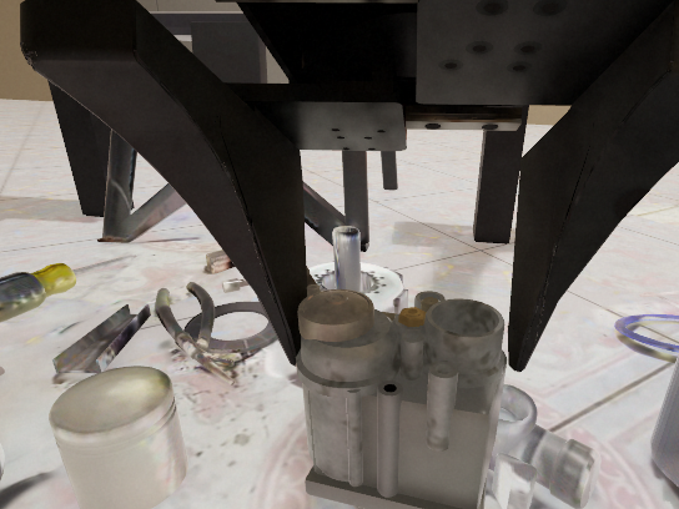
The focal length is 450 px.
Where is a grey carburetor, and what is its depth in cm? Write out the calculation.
Pixel: (405, 444)
Edges: (303, 390), (497, 420)
Apparent size = √((497 - 303)² + (420 - 390)²) = 196 px
True size ≈ 6.5 cm
Distance from the camera = focal length · true size / apparent size = 450 · 6.5 / 196 = 14.9 cm
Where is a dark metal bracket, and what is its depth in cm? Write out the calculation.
Pixel: (99, 347)
Edges: (67, 372), (149, 311)
Apparent size = √((149 - 67)² + (372 - 311)²) = 102 px
True size ≈ 9.1 cm
Distance from the camera = focal length · true size / apparent size = 450 · 9.1 / 102 = 40.1 cm
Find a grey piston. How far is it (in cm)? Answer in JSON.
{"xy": [122, 479], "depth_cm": 23.8}
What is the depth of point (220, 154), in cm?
10.1
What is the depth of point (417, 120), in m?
0.155
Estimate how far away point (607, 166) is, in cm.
9.9
